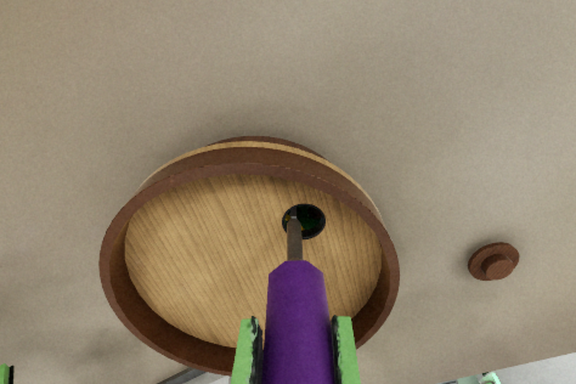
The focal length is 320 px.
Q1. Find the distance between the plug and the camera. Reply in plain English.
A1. The camera is 0.250 metres from the plug.

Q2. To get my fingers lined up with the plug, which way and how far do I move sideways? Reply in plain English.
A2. I'd say 0.153 metres to the right.

